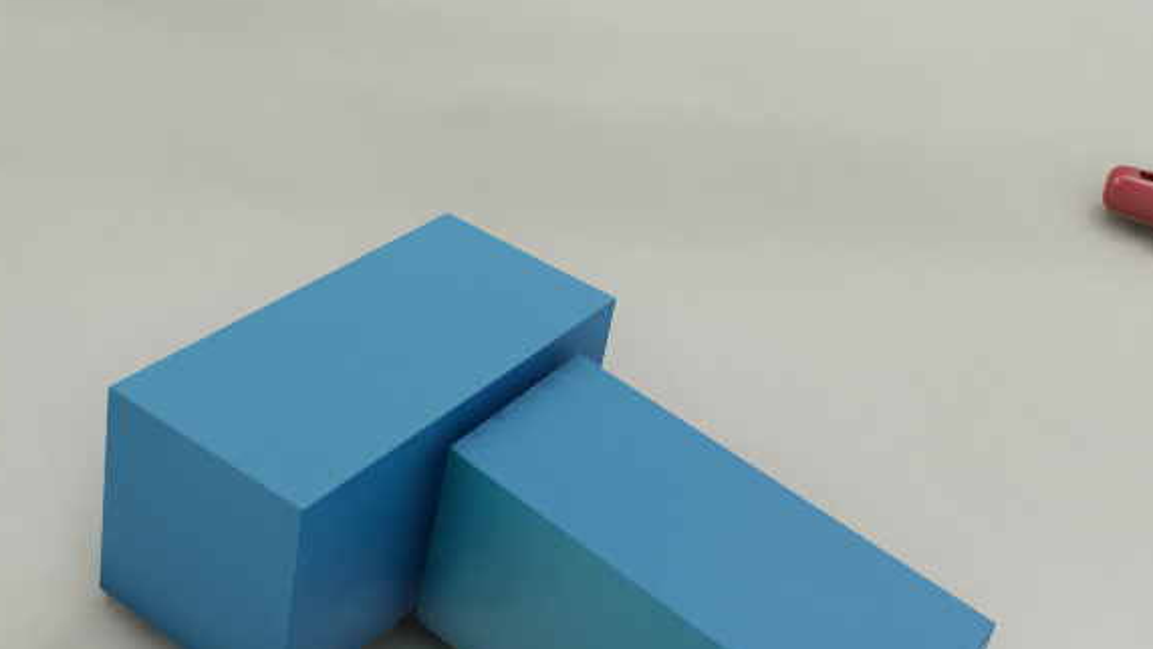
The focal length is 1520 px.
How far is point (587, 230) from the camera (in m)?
0.376
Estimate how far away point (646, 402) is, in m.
0.256
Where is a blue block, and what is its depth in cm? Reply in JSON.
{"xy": [345, 404], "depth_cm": 23.5}
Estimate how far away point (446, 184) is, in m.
0.385
